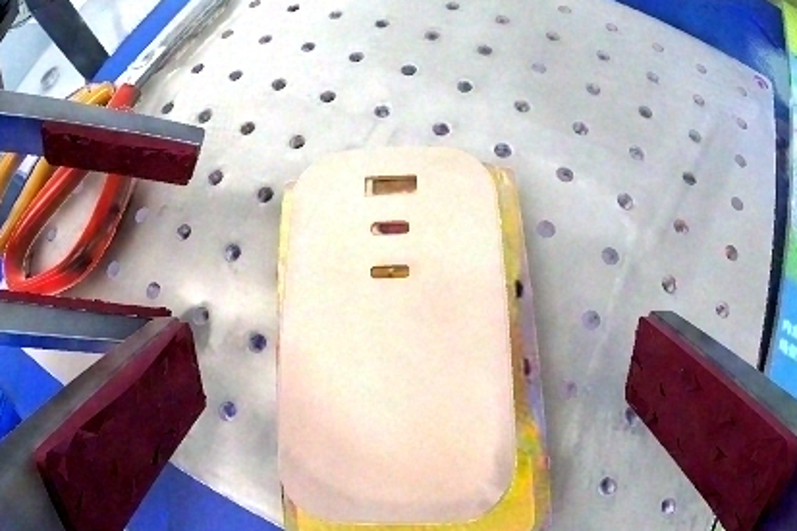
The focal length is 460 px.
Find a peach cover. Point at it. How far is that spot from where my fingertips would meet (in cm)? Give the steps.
Where the fingertips would meet: at (414, 365), depth ≈ 7.5 cm
Peach cover: at (373, 425), depth ≈ 9.3 cm
Forward = object depth - fingertip depth = 9.3 - 7.5 = 1.8 cm
Right of the fingertips ≈ -1.0 cm
Down from the fingertips ≈ 1.5 cm
Distance = √(forward² + right² + down²) = √(1.8² + (-1.0)² + 1.5²) = 2.5 cm
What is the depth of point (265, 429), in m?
0.13
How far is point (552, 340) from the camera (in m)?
0.14
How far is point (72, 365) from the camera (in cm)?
13.5
